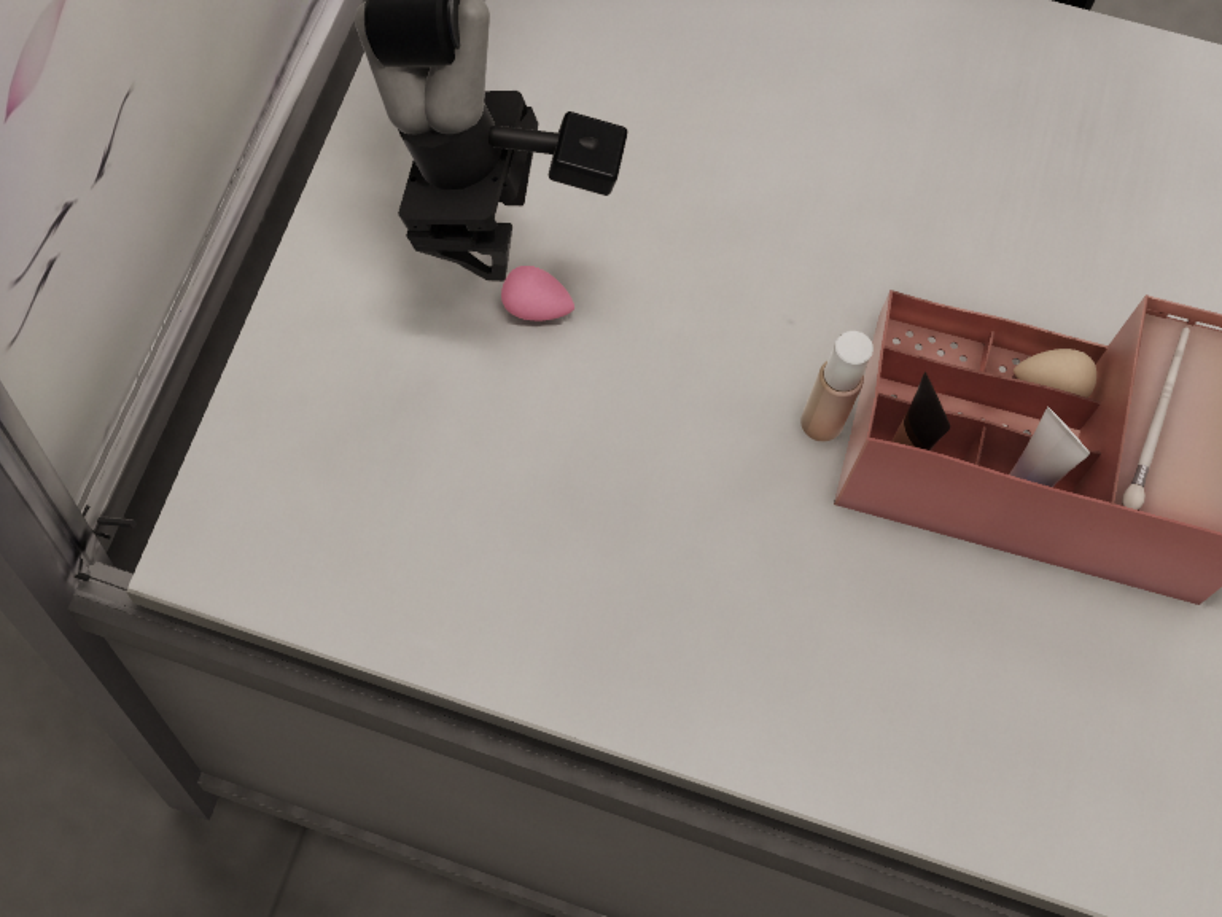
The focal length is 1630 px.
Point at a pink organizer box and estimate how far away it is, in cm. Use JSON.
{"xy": [965, 478], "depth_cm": 106.1}
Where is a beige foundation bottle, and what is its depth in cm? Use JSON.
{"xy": [828, 411], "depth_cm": 112.7}
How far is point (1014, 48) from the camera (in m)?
1.312
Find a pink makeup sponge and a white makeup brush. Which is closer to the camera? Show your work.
Pink makeup sponge: at (519, 300), depth: about 118.6 cm
White makeup brush: at (1130, 495), depth: about 104.7 cm
Comparison: 104.7 < 118.6
Closer: white makeup brush
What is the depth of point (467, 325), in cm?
121.4
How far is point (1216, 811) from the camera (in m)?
1.065
